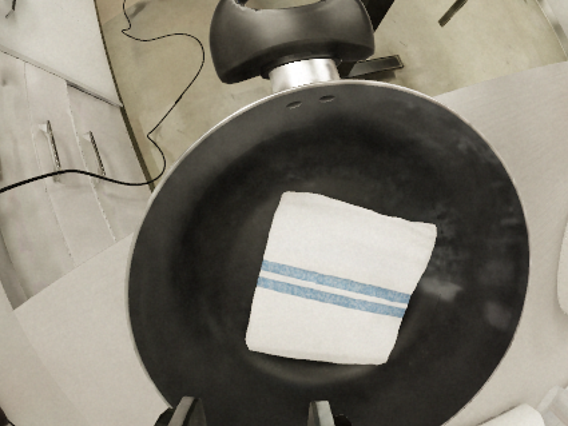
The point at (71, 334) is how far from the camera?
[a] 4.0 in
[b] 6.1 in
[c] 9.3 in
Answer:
[c] 9.3 in
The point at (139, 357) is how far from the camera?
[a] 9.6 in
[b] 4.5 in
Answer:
[b] 4.5 in
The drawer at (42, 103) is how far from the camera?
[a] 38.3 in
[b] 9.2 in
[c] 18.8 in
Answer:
[c] 18.8 in
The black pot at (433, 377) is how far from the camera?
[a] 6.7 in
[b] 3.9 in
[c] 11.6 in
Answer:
[a] 6.7 in
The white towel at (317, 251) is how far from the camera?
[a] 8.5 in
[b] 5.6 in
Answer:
[a] 8.5 in
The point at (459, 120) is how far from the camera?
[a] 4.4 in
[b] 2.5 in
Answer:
[a] 4.4 in
